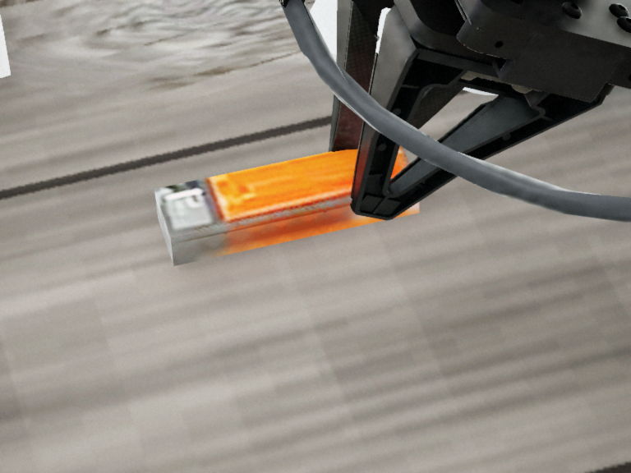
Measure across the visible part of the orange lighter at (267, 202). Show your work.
True size ≈ 2.5 cm
Edges: (259, 166), (276, 243)
Size in pixels = √((276 − 259)² + (243 − 166)²) = 79 px
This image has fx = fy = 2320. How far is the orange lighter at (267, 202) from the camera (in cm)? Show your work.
Distance from the camera = focal length × true size / size in pixels = 2320 × 2.5 / 79 = 73.4 cm
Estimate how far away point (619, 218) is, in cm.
52.4
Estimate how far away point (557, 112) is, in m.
0.673
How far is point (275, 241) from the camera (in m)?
0.700
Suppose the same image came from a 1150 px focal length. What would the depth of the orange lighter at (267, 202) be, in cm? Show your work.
Distance from the camera = focal length × true size / size in pixels = 1150 × 2.5 / 79 = 36.4 cm
